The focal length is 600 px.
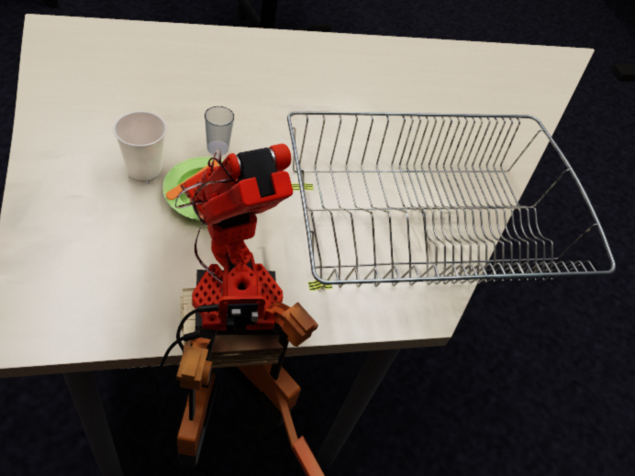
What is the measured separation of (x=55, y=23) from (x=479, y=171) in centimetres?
81.5

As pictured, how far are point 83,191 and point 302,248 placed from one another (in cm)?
33.2

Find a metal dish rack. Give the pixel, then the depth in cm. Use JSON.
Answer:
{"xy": [340, 282], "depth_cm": 72.8}

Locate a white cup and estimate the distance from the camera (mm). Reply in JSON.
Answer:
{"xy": [137, 128], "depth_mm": 878}

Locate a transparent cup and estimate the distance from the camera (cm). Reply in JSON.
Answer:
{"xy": [225, 118], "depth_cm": 93.4}

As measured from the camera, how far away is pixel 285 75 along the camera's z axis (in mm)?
1102

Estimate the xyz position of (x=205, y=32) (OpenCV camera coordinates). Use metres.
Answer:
(-0.217, -0.397, 1.144)

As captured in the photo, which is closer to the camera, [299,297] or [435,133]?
[299,297]

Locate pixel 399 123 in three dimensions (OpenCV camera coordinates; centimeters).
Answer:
(14.6, -20.4, 107.0)

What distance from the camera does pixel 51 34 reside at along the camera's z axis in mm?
1067

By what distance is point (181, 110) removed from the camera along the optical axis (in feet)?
3.278

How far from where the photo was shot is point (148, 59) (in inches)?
42.03

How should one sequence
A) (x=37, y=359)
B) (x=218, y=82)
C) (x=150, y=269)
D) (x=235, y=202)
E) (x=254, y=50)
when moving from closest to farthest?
(x=235, y=202) → (x=37, y=359) → (x=150, y=269) → (x=218, y=82) → (x=254, y=50)

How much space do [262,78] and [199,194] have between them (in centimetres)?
47.4

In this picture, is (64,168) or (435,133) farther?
(435,133)

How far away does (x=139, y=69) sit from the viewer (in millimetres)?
1047

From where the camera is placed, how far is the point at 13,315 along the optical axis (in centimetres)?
72.4

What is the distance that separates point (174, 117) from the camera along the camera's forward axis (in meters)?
0.986

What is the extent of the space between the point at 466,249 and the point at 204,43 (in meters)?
0.621

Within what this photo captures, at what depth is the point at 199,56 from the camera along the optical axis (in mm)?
1096
